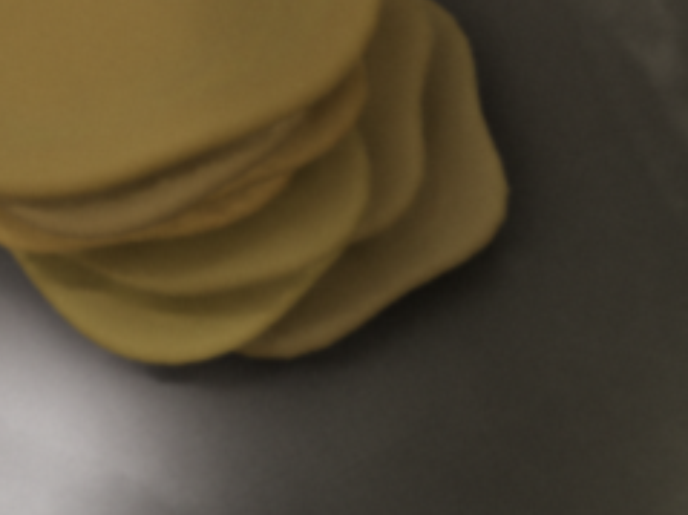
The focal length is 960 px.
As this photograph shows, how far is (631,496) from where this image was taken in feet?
0.458

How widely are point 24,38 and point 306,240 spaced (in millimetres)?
51

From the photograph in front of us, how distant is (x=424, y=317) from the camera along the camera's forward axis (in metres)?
0.151

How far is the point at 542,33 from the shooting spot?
0.168 m

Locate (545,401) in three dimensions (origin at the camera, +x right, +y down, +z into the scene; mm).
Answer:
(28, 20, 145)

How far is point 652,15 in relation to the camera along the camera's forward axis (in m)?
0.167

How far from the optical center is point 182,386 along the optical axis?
0.492ft

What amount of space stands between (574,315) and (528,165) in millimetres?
25

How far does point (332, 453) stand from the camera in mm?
144

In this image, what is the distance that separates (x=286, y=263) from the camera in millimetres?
134

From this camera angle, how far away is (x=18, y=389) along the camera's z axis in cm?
15.2

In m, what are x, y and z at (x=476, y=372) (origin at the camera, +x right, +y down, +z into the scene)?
(0.019, 0.017, 0.147)

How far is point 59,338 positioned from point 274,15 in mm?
64

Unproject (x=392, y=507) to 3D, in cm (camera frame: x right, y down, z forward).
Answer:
(0.6, 3.6, 14.1)

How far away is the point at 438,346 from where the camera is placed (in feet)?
0.490
